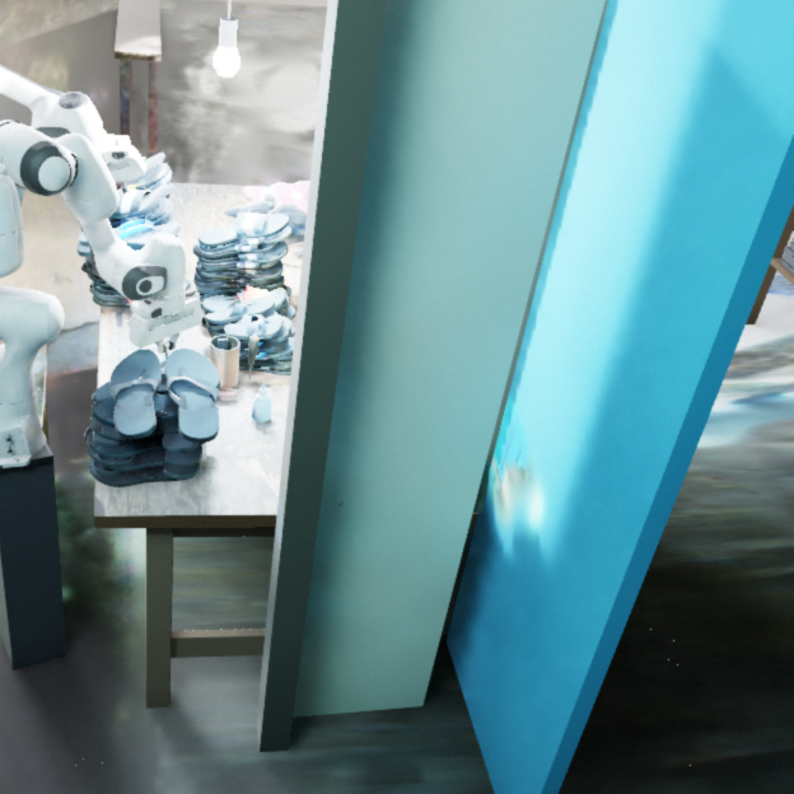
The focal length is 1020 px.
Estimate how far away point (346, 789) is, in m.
2.457
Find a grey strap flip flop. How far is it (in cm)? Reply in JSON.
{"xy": [130, 410], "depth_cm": 215.2}
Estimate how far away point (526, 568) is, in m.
2.276
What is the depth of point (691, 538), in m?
3.330
